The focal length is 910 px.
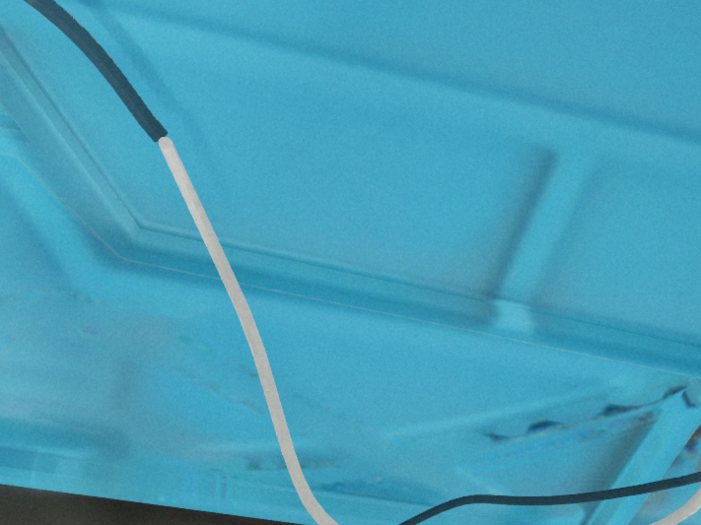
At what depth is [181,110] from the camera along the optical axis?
11.9cm

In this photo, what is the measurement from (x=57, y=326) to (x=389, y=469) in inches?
2.44

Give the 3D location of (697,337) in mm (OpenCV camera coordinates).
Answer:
(56, 12, 144)

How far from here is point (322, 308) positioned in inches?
5.49

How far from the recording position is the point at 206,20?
11.2 centimetres

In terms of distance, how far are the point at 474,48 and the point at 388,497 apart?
88 millimetres

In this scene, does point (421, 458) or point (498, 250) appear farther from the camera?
point (421, 458)

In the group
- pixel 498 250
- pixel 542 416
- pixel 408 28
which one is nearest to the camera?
pixel 408 28

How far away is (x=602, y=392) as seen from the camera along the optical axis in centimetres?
15.1

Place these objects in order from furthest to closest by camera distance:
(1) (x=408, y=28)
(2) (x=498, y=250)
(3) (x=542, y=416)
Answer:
1. (3) (x=542, y=416)
2. (2) (x=498, y=250)
3. (1) (x=408, y=28)

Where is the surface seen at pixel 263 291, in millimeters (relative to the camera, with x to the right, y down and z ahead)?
(-13, 4, 137)

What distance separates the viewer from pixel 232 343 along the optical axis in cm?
14.3

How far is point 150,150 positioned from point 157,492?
0.065m

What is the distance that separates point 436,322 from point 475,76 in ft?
0.124

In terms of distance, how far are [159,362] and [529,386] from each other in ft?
0.198

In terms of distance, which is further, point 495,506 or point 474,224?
point 495,506

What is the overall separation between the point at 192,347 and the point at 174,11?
55 mm

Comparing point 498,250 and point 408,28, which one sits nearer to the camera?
point 408,28

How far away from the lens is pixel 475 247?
13.3 cm

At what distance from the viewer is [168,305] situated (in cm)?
13.9

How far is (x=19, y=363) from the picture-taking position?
0.478ft

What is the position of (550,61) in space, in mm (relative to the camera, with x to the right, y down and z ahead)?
(26, -26, 115)

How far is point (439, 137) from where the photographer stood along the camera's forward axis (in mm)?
122
